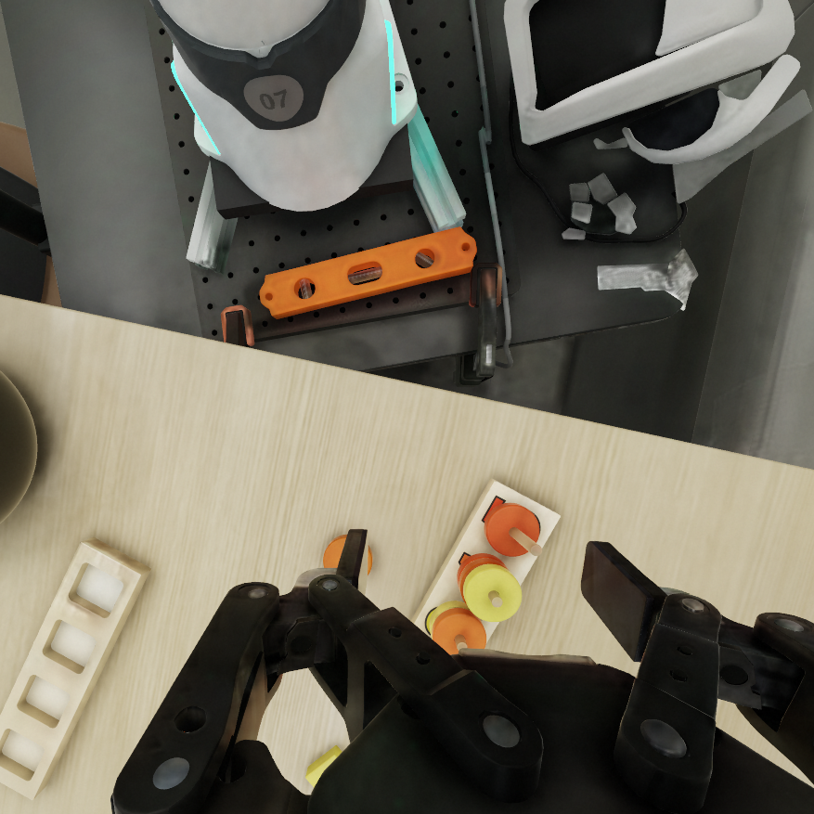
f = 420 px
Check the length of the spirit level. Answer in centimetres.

20.0

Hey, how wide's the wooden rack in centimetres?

5.6

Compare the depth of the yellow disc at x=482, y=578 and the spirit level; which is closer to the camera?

yellow disc

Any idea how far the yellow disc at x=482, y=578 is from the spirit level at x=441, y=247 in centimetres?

27.8

